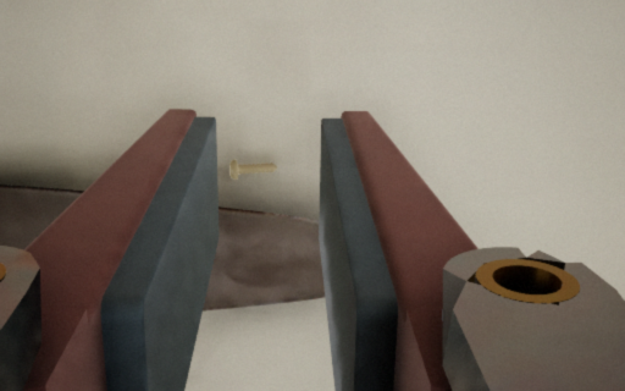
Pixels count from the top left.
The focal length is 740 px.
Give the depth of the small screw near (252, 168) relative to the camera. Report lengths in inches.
About 5.8 in

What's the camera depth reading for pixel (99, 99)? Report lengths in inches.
About 5.8 in

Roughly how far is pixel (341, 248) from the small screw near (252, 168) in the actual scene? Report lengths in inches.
About 3.2 in

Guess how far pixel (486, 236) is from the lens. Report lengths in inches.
About 6.1 in

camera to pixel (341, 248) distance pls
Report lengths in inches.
About 2.7 in

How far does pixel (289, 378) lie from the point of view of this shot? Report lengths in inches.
About 6.3 in

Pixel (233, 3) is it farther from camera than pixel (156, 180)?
Yes

